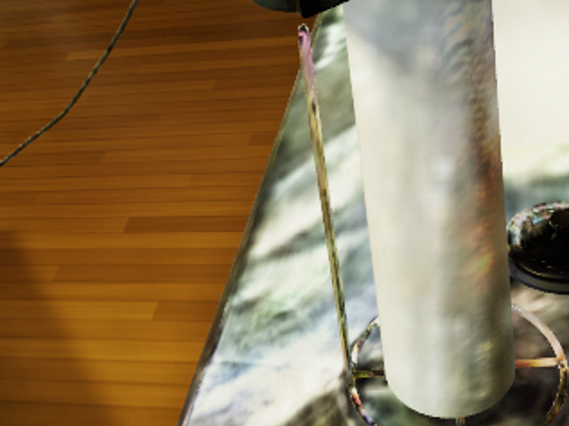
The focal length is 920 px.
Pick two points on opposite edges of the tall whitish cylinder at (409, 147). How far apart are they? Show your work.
Physical span: about 6.5 cm
Opposite edges: (359, 151), (500, 141)
Apparent span = sqrt((500 - 359)^2 + (151 - 141)^2) = 141 px
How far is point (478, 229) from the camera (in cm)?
43.5
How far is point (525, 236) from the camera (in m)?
0.610
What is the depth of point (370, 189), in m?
0.442
